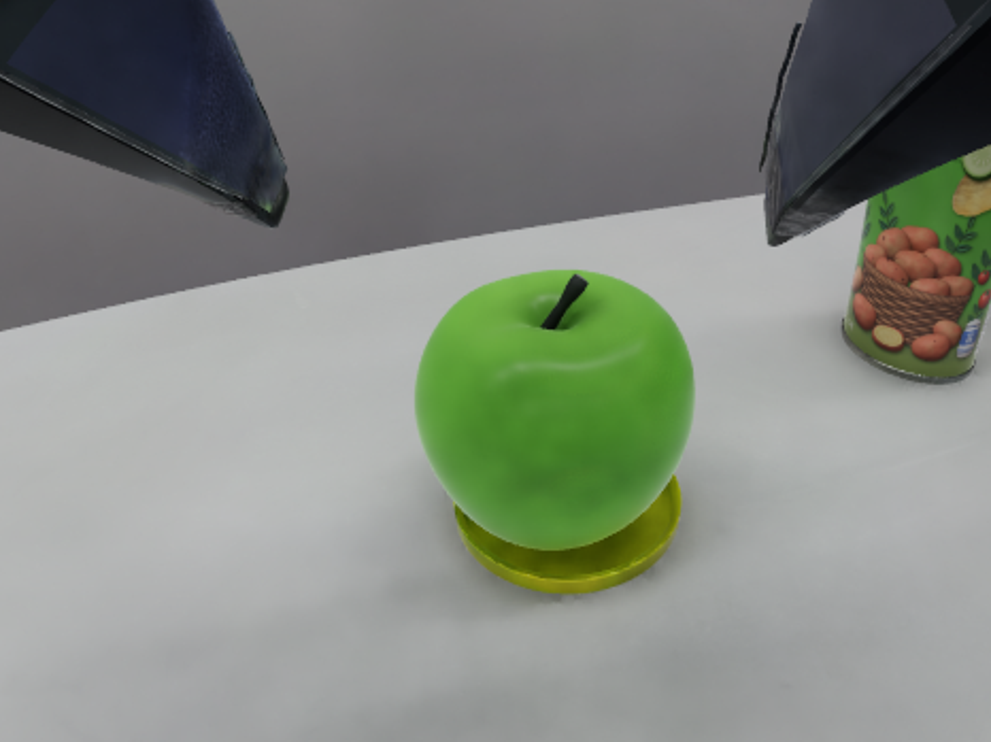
[request] how wide the green apple at (558, 436) is? A rough figure will do.
[reply] 3 in
[request] Give me the range from the camera to the green apple at (558, 436). A rough figure will do.
[reply] 7 in
